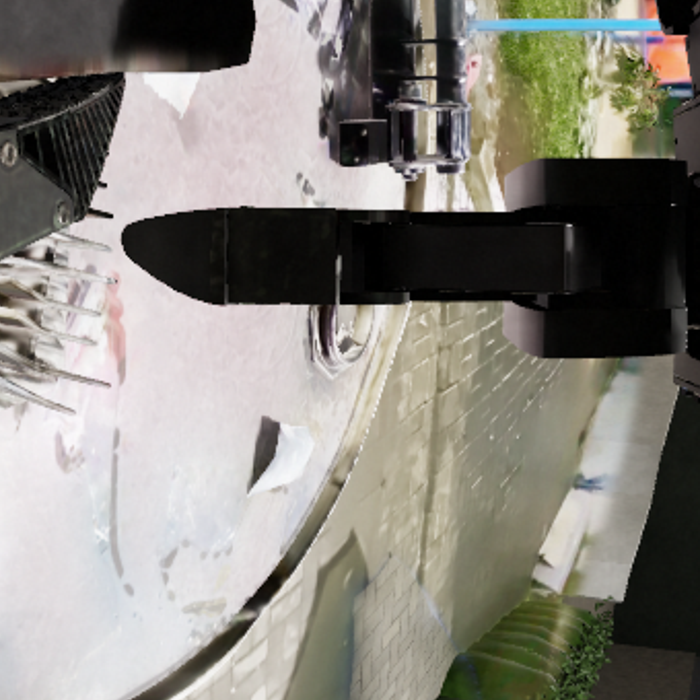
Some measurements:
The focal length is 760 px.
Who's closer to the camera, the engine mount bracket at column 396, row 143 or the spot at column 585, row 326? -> spot at column 585, row 326
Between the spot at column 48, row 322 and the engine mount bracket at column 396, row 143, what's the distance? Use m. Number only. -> 0.288
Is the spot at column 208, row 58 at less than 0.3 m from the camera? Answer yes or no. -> Yes
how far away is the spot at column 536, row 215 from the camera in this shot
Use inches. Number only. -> 8.7
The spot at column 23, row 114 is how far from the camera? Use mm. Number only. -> 143
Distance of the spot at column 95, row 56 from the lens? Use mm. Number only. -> 164
